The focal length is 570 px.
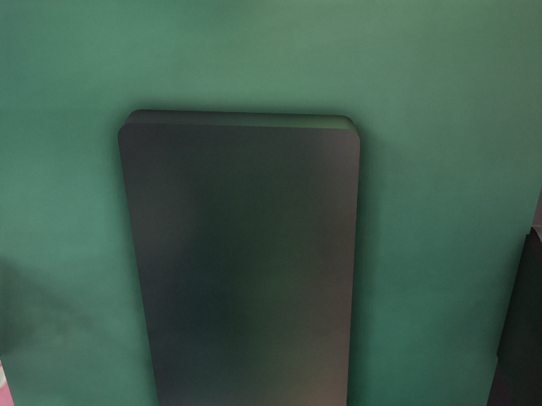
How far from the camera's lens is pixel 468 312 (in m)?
0.088

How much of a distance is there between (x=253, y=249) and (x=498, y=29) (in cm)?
4.1

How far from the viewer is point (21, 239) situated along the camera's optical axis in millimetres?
81

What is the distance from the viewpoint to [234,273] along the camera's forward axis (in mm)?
78

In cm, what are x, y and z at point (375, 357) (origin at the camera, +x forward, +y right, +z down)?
(9.2, 1.7, 2.5)

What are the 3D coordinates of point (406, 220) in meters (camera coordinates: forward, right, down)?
(0.080, 0.019, 0.003)

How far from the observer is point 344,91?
71 mm

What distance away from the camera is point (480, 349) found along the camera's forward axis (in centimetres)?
9.1

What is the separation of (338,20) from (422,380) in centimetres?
6.1

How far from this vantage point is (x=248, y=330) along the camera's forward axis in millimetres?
83

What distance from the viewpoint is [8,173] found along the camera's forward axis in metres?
0.076

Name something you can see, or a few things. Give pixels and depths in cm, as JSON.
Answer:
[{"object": "small rectangular block", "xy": [269, 277], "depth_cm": 7.8}]

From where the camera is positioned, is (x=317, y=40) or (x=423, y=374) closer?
(x=317, y=40)

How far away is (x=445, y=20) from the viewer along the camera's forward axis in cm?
6.7

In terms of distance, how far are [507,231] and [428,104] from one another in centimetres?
2.3

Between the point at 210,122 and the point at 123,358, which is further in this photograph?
the point at 123,358
